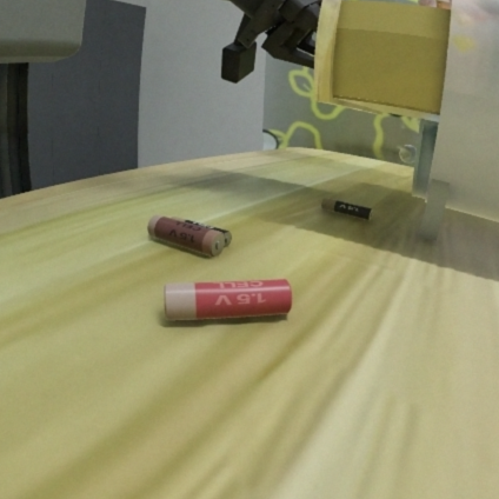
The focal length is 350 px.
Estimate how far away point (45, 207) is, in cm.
24.5
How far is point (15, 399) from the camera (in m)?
0.08
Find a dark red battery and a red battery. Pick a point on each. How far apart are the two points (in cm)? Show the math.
Dark red battery: at (162, 231), depth ~ 19.5 cm
Red battery: at (259, 304), depth ~ 13.1 cm
Gap in the image plane ~ 6.7 cm
Depth gap = 19.5 - 13.1 = 6.4 cm
Straight-line distance = sqrt(gap in the image plane**2 + depth gap**2) = sqrt(6.7**2 + 6.4**2) = 9.3 cm
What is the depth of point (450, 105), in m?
0.18
